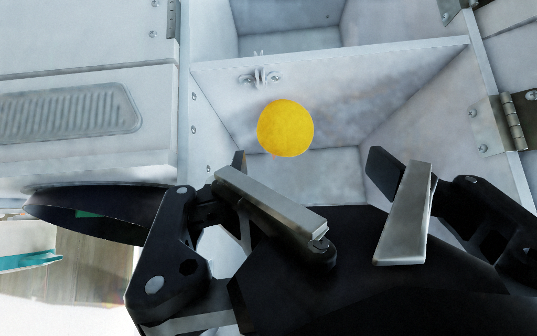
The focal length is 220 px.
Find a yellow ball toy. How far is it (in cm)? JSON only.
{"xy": [280, 117], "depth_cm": 22.3}
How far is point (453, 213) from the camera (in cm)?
10.8
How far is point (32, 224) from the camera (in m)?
0.284
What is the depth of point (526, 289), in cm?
6.7
